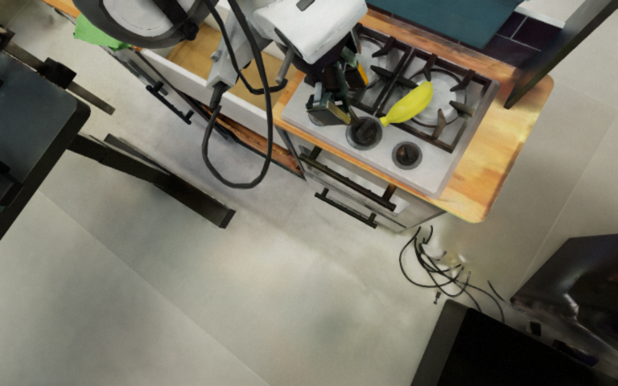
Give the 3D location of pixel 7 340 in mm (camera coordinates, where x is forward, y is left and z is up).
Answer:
(1135, 1115, -546)

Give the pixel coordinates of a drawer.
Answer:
[311, 181]

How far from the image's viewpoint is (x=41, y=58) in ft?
4.578

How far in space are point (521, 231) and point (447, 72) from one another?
0.741 m

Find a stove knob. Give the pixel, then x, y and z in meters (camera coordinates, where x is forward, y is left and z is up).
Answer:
(360, 132), at (0.487, -0.082, 0.096)

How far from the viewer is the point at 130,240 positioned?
1156 millimetres

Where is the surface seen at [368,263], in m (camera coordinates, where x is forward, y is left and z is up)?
(1.031, -0.199, -0.237)

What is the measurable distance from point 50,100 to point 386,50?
0.528 m

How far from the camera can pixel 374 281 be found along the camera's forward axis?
101.7 centimetres

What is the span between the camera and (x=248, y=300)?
1.055 meters

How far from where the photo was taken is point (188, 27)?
0.234 m

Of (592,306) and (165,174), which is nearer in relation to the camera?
(592,306)

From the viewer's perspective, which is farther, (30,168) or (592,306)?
(592,306)

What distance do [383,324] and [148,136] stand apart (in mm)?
1131

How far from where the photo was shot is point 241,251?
109.4 cm

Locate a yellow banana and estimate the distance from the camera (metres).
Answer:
(400, 112), 0.463 metres

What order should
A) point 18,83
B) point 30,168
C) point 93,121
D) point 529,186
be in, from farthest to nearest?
point 93,121 > point 529,186 > point 18,83 > point 30,168

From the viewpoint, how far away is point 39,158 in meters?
0.436

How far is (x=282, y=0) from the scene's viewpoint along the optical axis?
247 millimetres

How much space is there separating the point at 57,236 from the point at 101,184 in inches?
10.20
